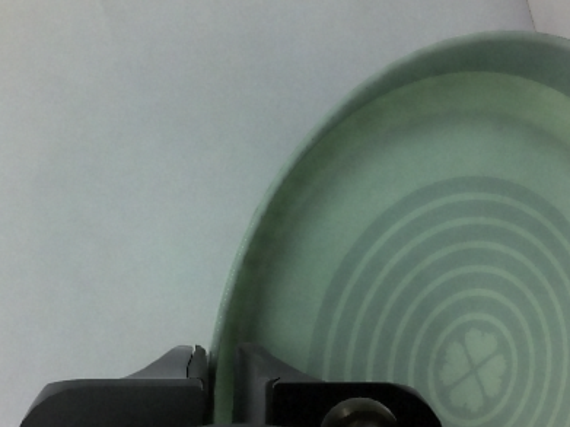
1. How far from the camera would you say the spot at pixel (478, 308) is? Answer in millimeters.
207 millimeters.
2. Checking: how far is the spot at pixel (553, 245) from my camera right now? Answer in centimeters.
22.1 centimeters.
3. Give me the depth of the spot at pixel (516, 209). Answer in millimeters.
214 millimeters.
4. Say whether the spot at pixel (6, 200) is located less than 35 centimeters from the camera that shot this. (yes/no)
Yes.
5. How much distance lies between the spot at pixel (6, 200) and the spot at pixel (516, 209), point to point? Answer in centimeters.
19.1 centimeters.
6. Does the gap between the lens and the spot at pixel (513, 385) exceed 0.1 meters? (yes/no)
Yes.
